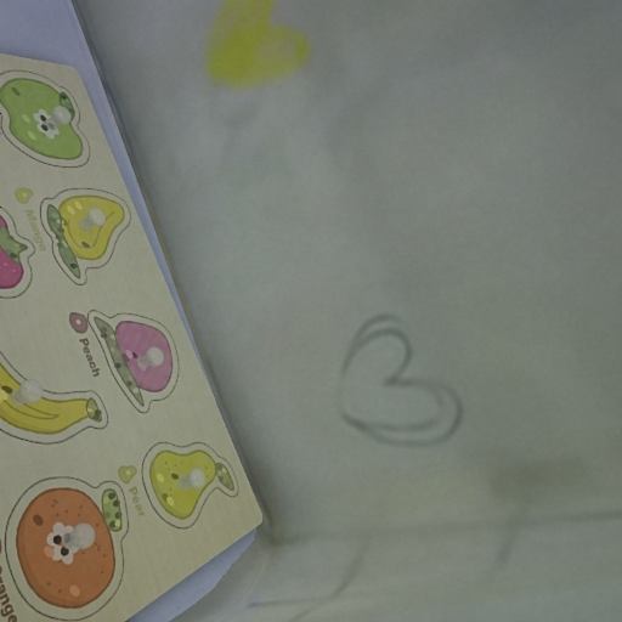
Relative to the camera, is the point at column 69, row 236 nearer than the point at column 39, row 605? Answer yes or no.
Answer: No.
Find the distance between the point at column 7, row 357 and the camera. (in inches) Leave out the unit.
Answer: 12.6
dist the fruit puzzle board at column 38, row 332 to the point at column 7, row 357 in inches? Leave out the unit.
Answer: 0.9
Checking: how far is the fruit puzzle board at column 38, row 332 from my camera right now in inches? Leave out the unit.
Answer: 13.3
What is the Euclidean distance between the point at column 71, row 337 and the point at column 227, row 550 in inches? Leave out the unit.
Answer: 5.9
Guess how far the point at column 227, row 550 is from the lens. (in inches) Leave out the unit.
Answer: 15.4
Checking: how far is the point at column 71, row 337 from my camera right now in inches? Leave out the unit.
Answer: 13.9
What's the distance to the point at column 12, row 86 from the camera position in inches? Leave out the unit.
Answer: 15.1
